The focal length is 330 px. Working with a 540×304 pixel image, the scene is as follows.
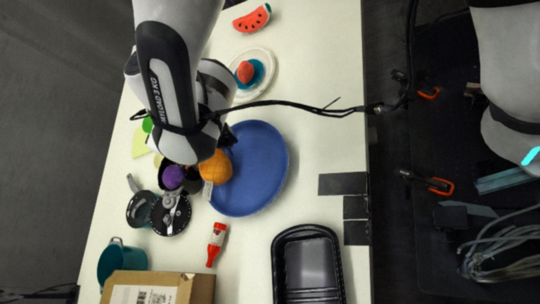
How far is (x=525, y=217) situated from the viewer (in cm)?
55.0

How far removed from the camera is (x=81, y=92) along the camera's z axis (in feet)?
4.541

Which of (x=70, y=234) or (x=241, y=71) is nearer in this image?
(x=241, y=71)

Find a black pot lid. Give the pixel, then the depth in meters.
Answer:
(180, 210), 0.899 meters

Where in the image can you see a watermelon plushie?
(259, 18)

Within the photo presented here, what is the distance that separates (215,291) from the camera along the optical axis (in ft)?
2.582

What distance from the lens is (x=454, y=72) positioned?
703 millimetres

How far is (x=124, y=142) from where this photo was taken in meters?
1.159

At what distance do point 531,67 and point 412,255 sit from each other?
46.18 inches

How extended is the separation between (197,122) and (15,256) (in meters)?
1.073

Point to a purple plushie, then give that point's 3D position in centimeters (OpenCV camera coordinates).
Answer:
(174,177), at (-24.4, 6.5, 84.3)

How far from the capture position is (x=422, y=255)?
2.085 feet

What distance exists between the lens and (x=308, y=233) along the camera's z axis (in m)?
0.693

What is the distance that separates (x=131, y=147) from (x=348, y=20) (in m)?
0.794

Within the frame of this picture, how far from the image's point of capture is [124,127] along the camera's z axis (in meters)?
1.189

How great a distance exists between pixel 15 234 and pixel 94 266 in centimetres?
34.0

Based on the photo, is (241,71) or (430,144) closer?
(430,144)

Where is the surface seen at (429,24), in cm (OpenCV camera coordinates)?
(37.2, -29.7, 77.2)

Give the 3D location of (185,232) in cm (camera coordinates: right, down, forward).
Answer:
(-22.7, 21.6, 89.2)

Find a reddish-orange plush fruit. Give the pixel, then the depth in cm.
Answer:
(242, 71), 90.2 cm

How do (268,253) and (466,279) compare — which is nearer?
(466,279)
